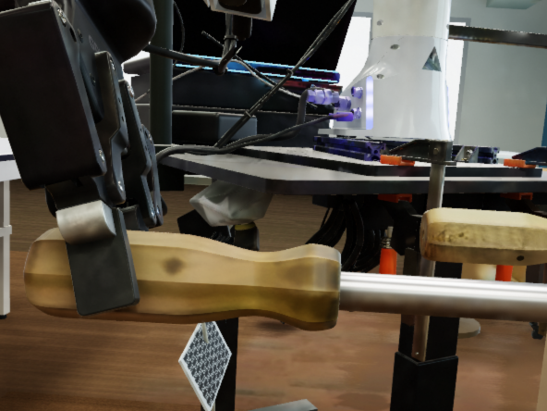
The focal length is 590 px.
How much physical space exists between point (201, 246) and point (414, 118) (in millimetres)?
629

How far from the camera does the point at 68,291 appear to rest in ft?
0.749

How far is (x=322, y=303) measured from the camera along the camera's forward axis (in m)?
0.222

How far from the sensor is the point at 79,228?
0.699ft

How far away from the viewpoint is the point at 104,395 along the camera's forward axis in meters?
1.854

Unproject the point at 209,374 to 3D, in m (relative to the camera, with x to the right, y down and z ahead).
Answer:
(-0.122, 0.323, 1.116)

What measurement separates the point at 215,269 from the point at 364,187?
16.11 inches

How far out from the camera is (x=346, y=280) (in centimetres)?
23.1

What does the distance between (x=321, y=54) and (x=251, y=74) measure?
0.537ft

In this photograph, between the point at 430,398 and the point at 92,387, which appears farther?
the point at 92,387

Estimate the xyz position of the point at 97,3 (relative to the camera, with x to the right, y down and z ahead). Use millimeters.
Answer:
(-72, -83, 248)

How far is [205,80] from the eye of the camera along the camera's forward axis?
3.593ft

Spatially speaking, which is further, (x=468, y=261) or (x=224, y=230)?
(x=224, y=230)

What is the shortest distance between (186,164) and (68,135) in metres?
0.611

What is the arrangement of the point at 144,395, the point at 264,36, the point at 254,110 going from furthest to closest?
1. the point at 144,395
2. the point at 264,36
3. the point at 254,110

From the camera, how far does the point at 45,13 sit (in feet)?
0.641

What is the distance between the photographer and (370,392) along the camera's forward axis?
6.409 feet
